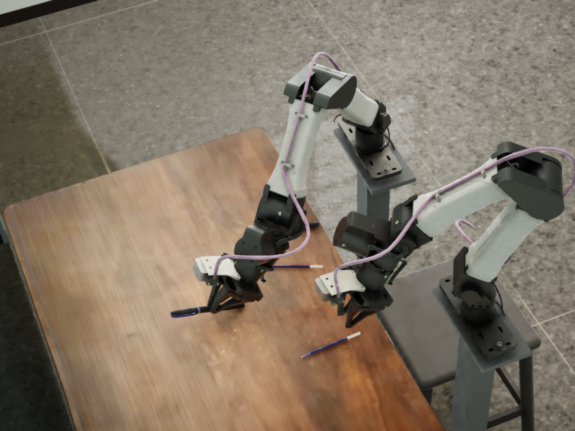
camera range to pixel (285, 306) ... 7.7 feet
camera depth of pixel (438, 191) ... 6.7 feet
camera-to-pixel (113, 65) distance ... 13.2 feet
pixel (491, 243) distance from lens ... 6.8 feet
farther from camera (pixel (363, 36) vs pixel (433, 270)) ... Pixel (363, 36)
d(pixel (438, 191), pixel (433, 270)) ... 2.5 feet
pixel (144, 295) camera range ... 7.8 feet
